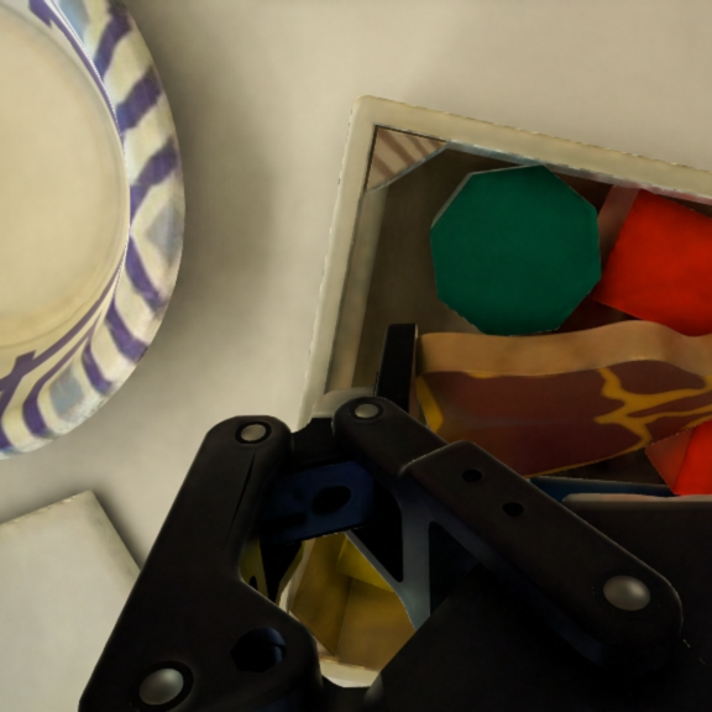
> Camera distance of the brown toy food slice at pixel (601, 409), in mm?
roughly 164 mm
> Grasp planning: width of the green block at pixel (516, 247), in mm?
roughly 38 mm
